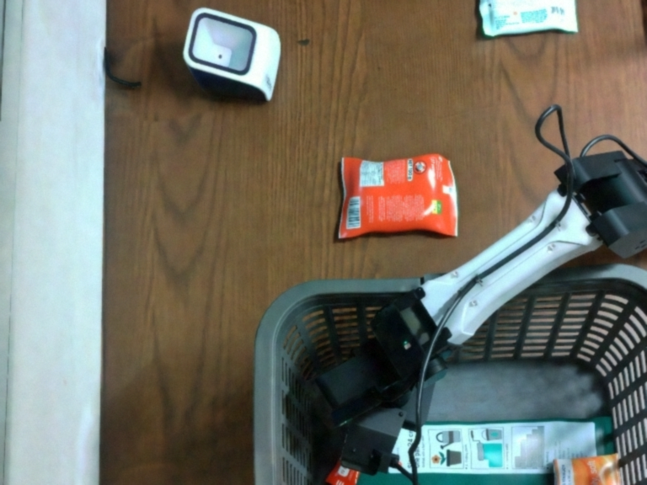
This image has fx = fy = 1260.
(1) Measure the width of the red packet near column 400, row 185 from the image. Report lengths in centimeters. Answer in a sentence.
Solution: I'd estimate 9 cm.
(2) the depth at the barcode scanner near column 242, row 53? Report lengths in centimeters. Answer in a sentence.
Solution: That's 166 cm.
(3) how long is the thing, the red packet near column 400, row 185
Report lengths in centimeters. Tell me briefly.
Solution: Around 14 cm, longest side.
